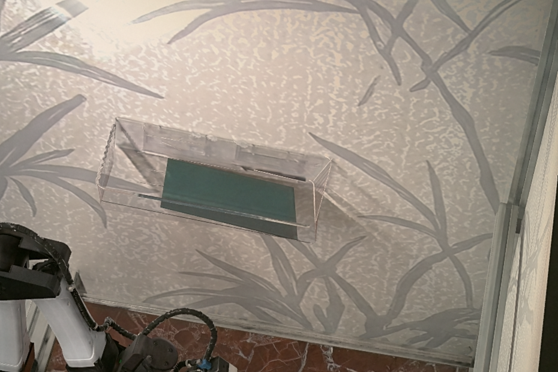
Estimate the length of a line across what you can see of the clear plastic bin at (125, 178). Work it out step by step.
True span ≈ 36.0 cm
Opposite edges: (100, 162), (321, 201)
Apparent span = √((321 − 100)² + (201 − 162)²) = 224 px
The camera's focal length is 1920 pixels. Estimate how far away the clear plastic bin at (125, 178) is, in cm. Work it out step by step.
Distance = focal length × true span / apparent span = 1920 × 36.0 / 224 = 308.6 cm
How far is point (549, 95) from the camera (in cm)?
281.5
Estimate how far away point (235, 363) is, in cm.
327.3
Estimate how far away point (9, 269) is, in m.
2.859
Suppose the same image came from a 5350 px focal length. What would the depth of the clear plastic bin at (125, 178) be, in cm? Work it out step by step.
Distance = focal length × true span / apparent span = 5350 × 36.0 / 224 = 859.8 cm
